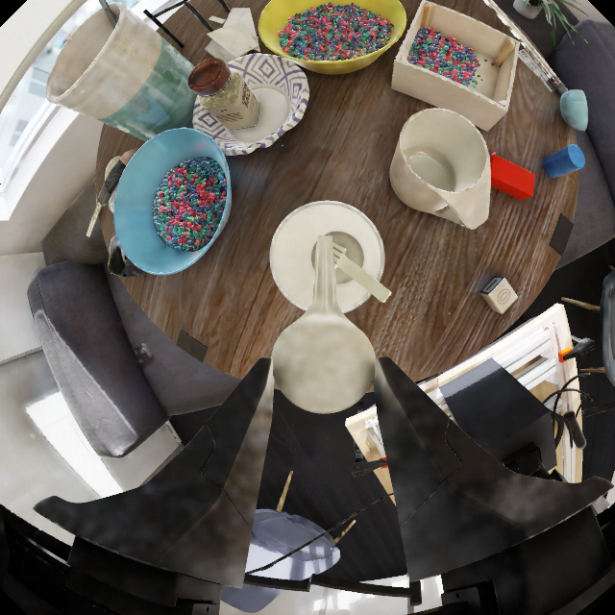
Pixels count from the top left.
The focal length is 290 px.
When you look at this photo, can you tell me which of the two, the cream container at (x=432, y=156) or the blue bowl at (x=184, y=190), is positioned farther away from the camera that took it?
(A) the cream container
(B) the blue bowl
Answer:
B
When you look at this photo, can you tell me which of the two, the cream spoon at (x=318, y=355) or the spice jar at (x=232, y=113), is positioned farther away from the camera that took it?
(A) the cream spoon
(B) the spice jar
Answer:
B
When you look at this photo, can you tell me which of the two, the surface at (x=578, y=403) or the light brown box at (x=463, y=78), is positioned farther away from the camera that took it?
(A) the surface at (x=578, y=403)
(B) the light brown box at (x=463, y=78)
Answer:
A
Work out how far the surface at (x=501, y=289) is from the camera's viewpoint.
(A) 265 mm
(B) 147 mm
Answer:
A
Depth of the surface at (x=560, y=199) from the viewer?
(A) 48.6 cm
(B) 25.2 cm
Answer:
B
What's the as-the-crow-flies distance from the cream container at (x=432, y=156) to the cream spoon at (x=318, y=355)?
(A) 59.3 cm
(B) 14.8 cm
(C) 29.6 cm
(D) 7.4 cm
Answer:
C
